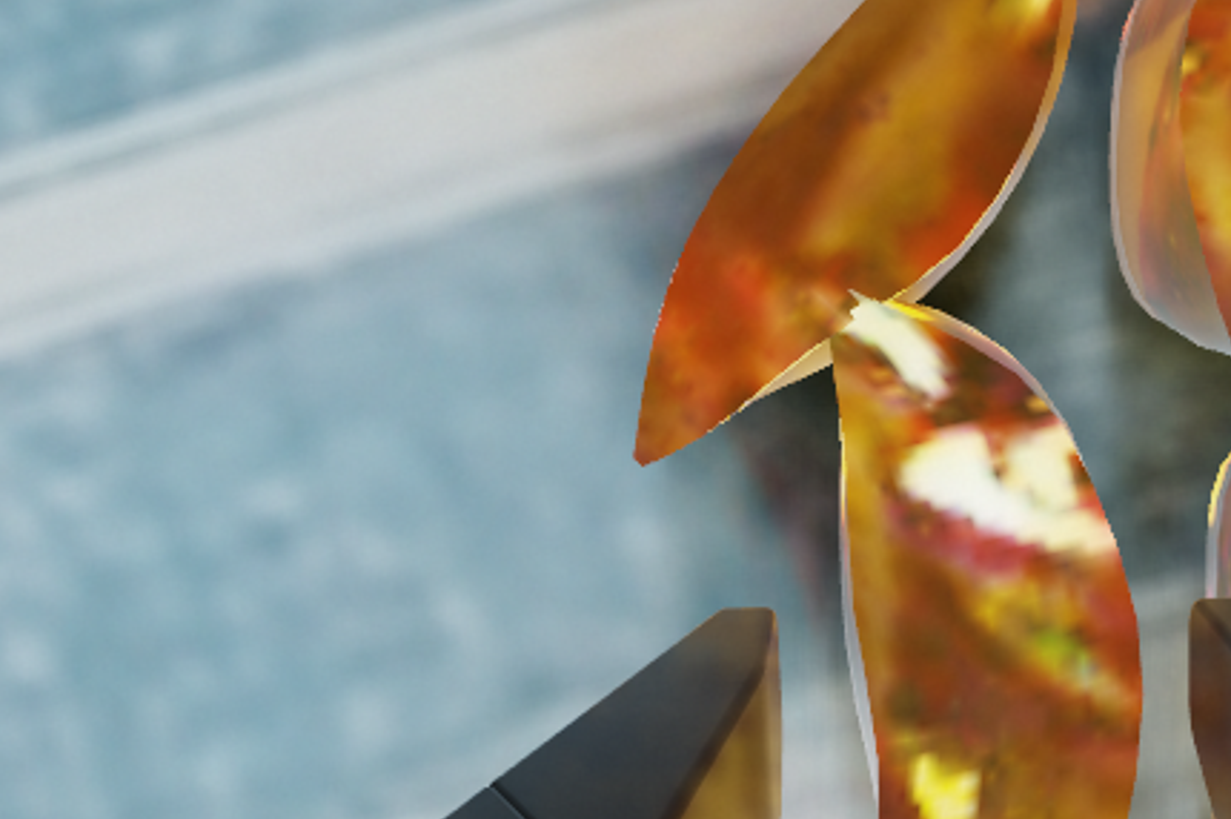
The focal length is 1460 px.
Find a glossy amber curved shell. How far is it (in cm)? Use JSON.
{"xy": [1003, 511], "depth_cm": 11.7}
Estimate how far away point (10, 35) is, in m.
0.159
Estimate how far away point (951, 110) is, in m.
0.120
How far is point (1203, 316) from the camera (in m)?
0.116
